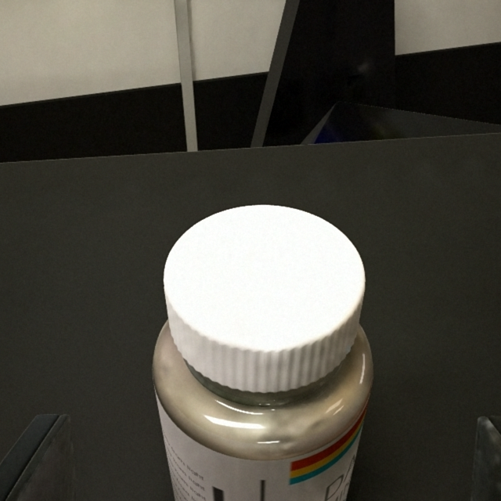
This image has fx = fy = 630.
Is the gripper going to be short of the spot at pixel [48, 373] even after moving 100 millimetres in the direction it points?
Nope.
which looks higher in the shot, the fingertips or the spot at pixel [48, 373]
The spot at pixel [48, 373].
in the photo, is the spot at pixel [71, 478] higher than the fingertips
Nope.
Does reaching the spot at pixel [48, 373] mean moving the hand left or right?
Left.
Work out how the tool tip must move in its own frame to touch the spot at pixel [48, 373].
81 millimetres left; 25 millimetres down; 85 millimetres forward.
